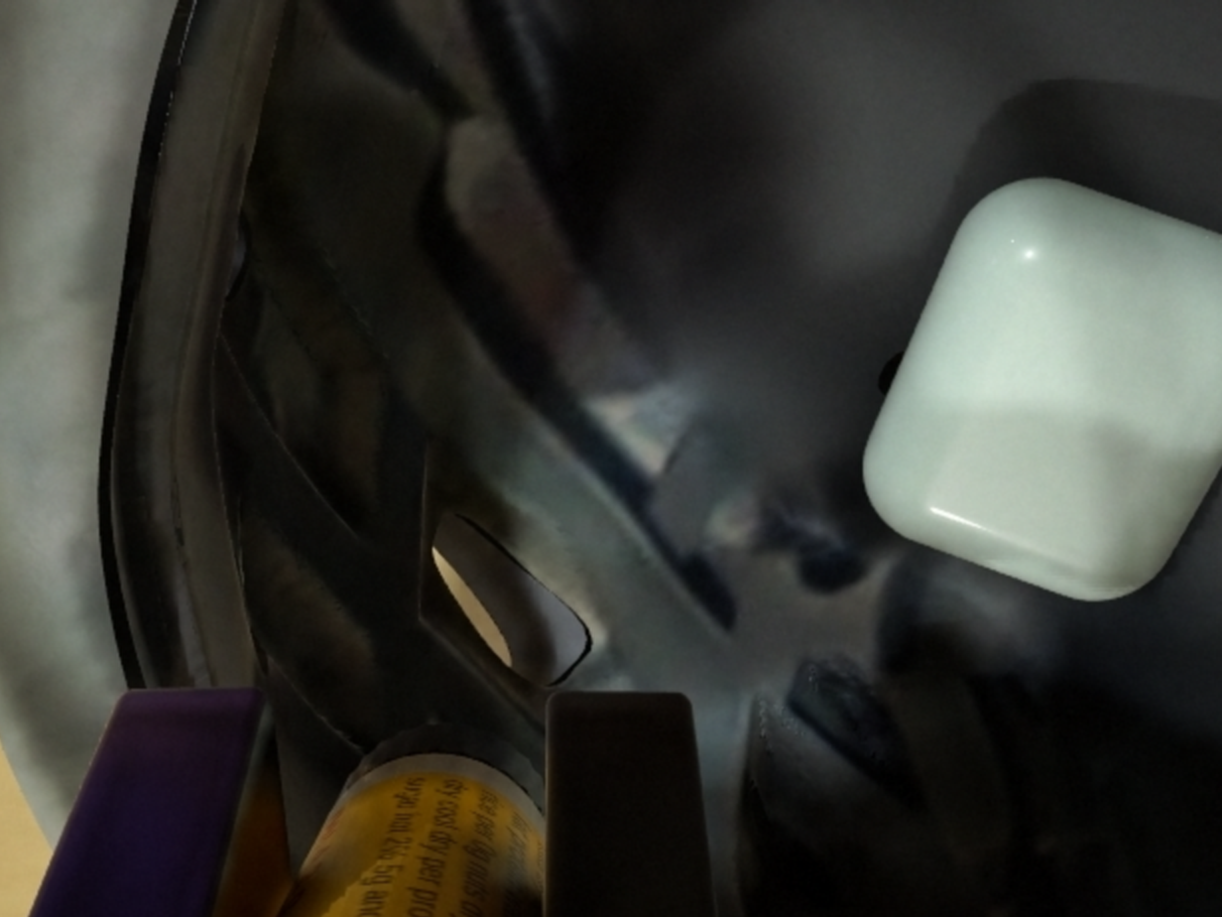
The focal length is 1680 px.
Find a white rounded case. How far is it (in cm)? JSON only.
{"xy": [988, 455], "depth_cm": 22.0}
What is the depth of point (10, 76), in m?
0.14
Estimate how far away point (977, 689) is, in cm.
25.6
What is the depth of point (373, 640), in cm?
22.3
